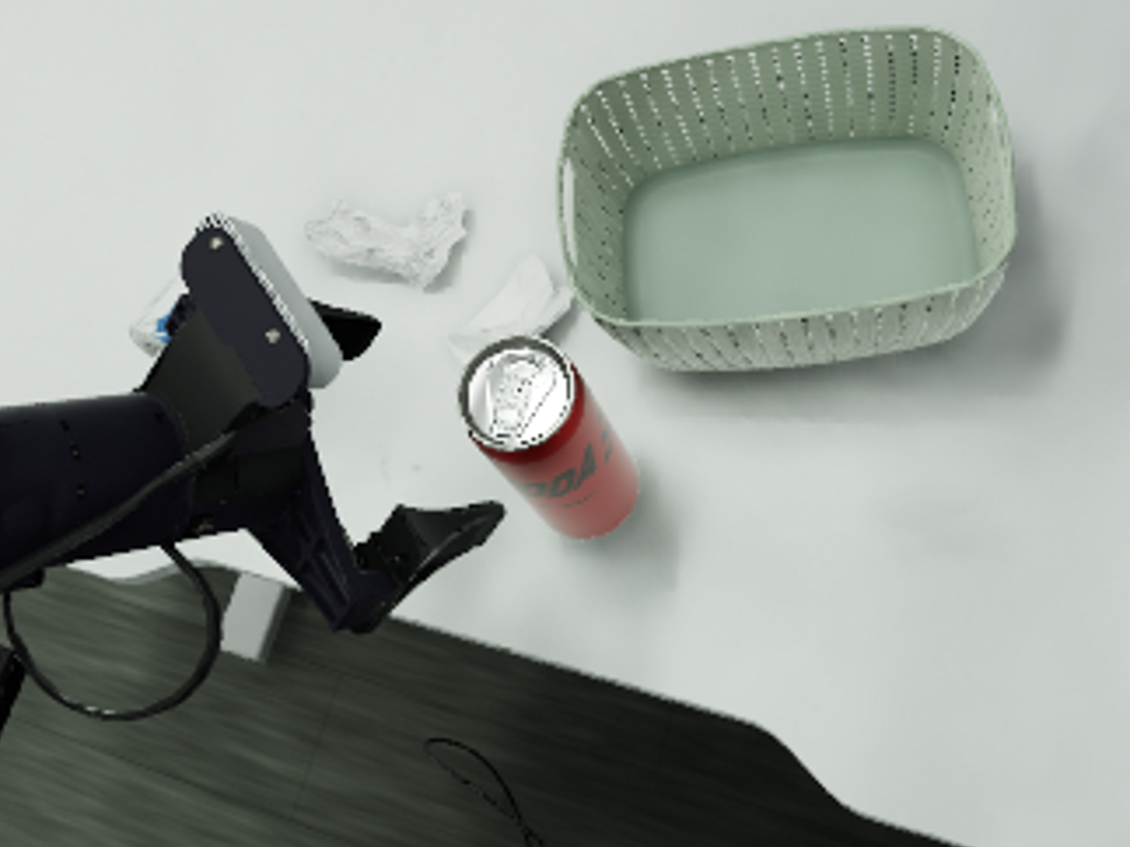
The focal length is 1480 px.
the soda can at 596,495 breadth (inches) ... 2.1
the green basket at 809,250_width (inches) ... 8.7
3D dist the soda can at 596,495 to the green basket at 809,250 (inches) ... 7.5
